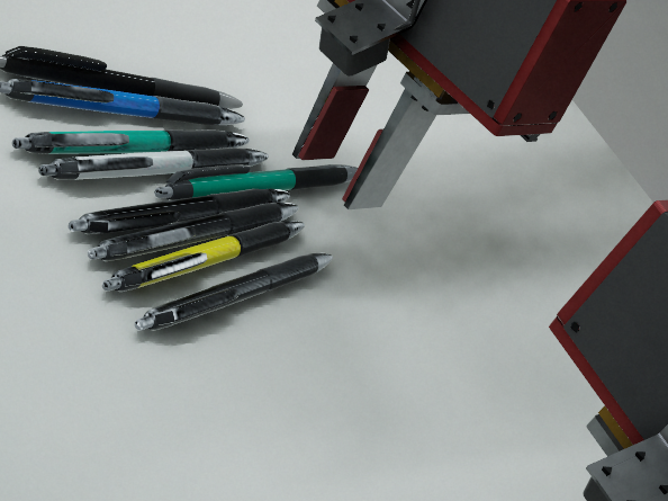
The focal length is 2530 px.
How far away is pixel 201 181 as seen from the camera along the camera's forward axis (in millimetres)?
1172

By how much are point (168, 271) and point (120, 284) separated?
2.5cm

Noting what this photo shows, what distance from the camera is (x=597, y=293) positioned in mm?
984

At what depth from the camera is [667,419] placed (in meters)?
0.964

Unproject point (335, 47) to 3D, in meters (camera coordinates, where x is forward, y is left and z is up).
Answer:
(1.142, -0.001, 0.091)

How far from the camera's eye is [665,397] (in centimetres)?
96.4

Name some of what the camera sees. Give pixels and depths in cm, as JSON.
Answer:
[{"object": "white click pen", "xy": [163, 161], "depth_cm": 116.7}, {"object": "blue click pen", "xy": [137, 104], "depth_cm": 118.9}, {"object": "black click pen", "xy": [200, 227], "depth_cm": 114.7}, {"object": "yellow click pen", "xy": [156, 268], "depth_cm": 110.1}]

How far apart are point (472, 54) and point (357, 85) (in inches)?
3.83

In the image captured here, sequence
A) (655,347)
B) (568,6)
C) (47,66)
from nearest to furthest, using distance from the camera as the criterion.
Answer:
(655,347) → (568,6) → (47,66)

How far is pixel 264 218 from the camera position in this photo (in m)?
1.182

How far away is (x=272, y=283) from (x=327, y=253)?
0.167 ft

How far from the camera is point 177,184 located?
3.808 feet

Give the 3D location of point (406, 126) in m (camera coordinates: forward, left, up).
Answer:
(1.175, -0.034, 0.057)

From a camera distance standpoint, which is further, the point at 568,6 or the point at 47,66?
the point at 47,66

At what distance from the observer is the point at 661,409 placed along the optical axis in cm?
96.5

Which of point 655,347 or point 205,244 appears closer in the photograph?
point 655,347

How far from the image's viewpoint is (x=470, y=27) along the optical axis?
1.125 metres

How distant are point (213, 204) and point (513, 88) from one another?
15.3 cm
